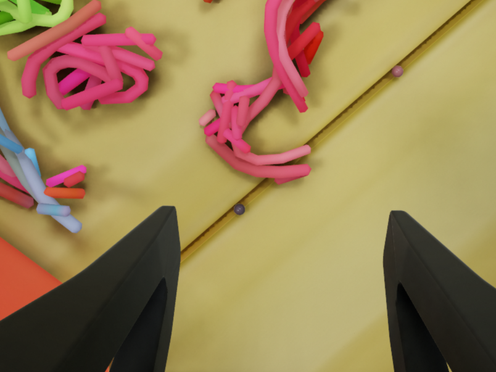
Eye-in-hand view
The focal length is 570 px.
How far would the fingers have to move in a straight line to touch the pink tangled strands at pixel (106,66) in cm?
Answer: 13.3
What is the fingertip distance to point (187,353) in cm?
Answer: 20.9
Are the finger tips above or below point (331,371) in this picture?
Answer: above
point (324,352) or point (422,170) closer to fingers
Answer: point (422,170)
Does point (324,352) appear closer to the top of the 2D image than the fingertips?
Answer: no
